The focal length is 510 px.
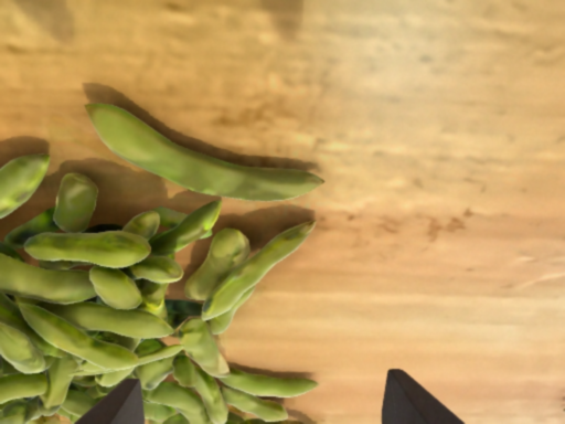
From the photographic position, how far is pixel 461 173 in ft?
0.54

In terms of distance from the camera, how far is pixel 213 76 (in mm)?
137

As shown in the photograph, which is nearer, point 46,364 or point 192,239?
point 192,239

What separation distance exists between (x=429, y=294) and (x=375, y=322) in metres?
0.03

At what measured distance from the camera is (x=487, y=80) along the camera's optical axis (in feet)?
0.46

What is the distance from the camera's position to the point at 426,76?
138mm

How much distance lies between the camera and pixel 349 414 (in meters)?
0.32

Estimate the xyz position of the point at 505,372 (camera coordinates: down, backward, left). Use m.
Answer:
(0.088, -0.278, -0.122)

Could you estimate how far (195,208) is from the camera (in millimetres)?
176

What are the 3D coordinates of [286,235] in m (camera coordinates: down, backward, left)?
(0.008, -0.173, -0.001)

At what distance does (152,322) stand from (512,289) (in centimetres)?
14.9

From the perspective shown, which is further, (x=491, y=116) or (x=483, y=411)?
(x=483, y=411)

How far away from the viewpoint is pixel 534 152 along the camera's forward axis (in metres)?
0.16

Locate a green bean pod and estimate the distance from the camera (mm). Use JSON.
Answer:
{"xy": [147, 142], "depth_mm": 143}

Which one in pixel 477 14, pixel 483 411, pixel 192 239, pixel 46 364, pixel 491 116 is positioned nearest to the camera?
pixel 477 14

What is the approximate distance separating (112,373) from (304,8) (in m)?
0.18

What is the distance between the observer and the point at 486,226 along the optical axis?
186 mm
